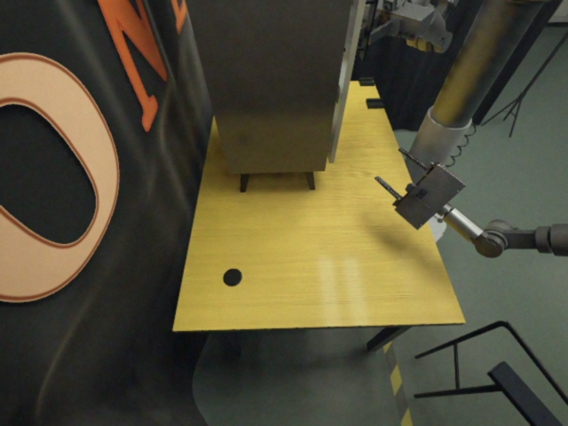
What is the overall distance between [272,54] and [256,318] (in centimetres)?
65.8

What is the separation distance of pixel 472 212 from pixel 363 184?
1.280 meters

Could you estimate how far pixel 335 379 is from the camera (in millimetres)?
1335

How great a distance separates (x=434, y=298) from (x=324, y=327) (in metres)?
0.327

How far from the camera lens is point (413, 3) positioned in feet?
2.250

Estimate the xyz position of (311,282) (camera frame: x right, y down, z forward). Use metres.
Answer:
(0.083, 0.206, 0.827)

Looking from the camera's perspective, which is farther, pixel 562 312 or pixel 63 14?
pixel 562 312

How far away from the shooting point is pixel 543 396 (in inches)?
50.58

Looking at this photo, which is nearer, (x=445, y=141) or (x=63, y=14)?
(x=63, y=14)

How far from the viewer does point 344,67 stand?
677 millimetres

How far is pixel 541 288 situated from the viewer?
1.571 metres

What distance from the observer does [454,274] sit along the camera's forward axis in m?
1.626

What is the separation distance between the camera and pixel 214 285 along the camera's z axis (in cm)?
82.7

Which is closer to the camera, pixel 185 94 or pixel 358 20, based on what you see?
pixel 358 20

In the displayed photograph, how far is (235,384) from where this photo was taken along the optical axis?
132.8 cm

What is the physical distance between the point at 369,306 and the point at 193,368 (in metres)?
0.982

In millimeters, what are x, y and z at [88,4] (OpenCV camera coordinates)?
(-320, -340, 457)

